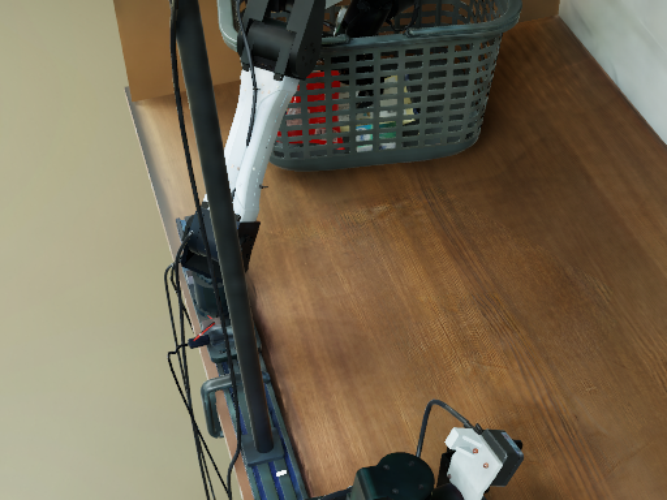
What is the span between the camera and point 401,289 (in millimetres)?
1562

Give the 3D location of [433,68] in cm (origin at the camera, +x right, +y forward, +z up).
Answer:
(14.6, 159.7, 26.5)

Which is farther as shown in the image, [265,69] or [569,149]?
[569,149]

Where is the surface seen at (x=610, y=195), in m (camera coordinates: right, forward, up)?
(0.428, 1.691, 0.084)

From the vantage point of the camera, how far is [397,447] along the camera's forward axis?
137.0cm

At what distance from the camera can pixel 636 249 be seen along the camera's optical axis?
160.6cm

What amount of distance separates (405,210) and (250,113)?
37.5 cm

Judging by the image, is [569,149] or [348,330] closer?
[348,330]

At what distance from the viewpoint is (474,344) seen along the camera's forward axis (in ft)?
4.876

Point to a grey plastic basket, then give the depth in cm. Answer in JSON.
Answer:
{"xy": [437, 129], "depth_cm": 177.5}

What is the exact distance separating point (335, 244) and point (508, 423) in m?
0.399

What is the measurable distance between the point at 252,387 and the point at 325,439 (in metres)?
0.184

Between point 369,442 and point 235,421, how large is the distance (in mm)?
171

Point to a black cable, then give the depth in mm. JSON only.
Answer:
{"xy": [185, 138], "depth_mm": 1014}

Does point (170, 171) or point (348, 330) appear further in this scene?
point (170, 171)

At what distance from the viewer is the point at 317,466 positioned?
1.353 metres

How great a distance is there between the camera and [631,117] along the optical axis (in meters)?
1.826

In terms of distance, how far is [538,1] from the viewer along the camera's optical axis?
6.623 feet

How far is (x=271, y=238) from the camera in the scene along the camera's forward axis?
1.644 meters
